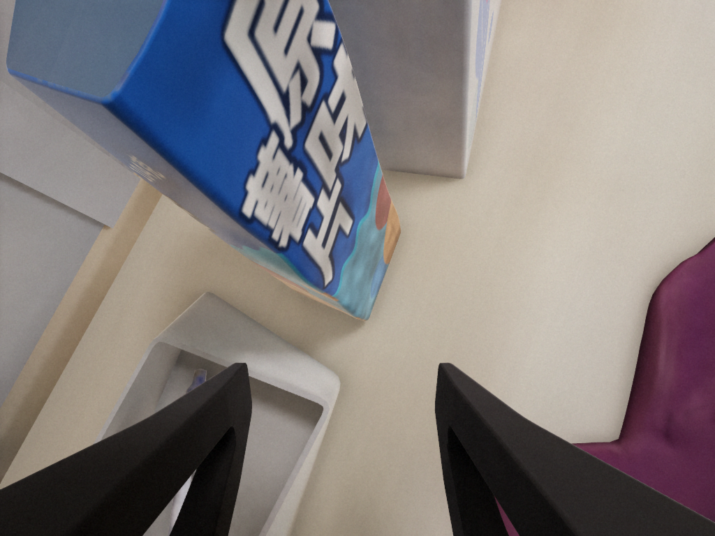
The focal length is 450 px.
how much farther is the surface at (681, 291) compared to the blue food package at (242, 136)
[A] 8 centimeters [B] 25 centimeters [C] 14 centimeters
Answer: [C]
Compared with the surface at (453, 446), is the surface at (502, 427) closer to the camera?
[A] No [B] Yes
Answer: [B]
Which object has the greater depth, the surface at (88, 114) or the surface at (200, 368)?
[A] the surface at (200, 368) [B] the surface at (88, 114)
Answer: [A]
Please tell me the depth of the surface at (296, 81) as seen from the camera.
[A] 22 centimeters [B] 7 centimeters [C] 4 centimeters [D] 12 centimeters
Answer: [D]
